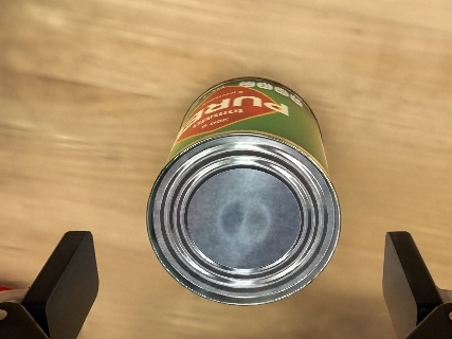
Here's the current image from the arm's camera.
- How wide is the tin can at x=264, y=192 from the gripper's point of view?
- around 6.5 cm
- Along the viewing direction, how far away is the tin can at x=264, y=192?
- around 20.1 cm
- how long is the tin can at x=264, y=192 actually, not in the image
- around 9.3 cm
